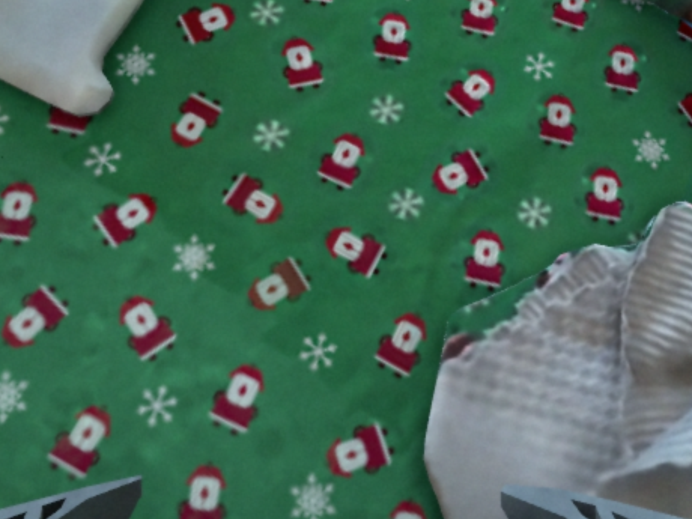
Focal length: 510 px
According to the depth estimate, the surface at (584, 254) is 190 mm from the camera.
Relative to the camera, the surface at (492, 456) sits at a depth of 172 mm.
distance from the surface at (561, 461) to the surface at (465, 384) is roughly 39 mm
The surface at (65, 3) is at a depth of 177 mm.
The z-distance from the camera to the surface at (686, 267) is 192 mm.
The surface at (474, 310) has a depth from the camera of 181 mm.
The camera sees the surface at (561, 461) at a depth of 176 mm.
